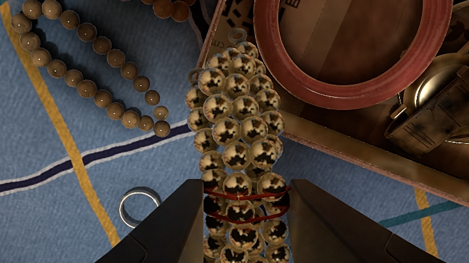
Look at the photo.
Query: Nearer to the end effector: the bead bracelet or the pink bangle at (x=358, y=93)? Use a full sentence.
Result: In the comparison of the pink bangle at (x=358, y=93) and the bead bracelet, the gripper's nearest is the pink bangle.
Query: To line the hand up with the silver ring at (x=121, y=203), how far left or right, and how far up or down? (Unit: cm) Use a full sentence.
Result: Centering the claw on the silver ring at (x=121, y=203) means moving it 5.3 cm to the left and 6.1 cm down.
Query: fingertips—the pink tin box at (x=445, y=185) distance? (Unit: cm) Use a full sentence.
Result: The straight-line distance between the gripper tips and the pink tin box at (x=445, y=185) is 12.3 cm.
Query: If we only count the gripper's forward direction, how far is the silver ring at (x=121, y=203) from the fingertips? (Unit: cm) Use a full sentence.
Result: Along the tool axis, the silver ring at (x=121, y=203) sits beyond the tool tip by 9.7 cm.
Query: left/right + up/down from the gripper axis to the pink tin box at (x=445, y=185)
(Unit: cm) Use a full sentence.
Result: To line the gripper up with the pink tin box at (x=445, y=185) in its own frame, it should move 9.6 cm to the right and 3.6 cm down.
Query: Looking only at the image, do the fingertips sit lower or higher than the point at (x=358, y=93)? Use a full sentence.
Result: The fingertips are lower in the image.
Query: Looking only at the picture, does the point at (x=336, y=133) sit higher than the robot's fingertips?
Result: Yes.
